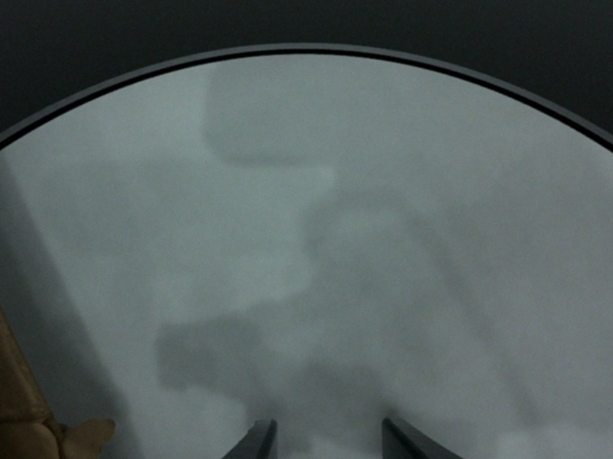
<question>How far do you reckon the point at (427, 17) is from the point at (41, 424)? I need it in cm.</question>
<answer>~13.2cm</answer>
<question>Let me know the depth of the point at (579, 39). I need it in cm.</question>
<answer>~1.6cm</answer>
<question>Which is further off, the point at (542, 60) or the point at (41, 424)?</question>
<answer>the point at (41, 424)</answer>
